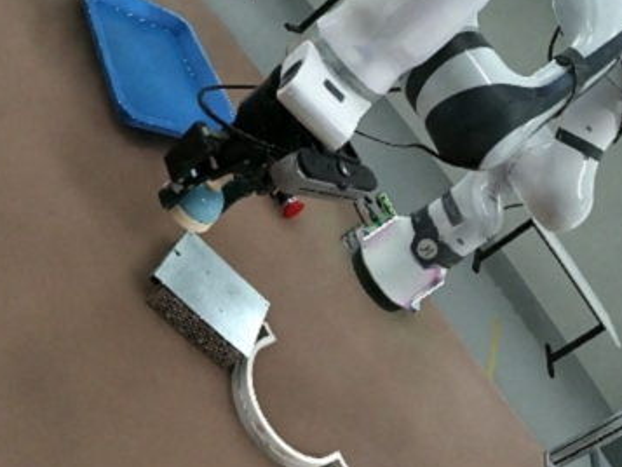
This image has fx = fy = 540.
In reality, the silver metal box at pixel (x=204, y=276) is 13.0 cm wide.
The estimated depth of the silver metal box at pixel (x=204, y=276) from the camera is 55.0 cm.
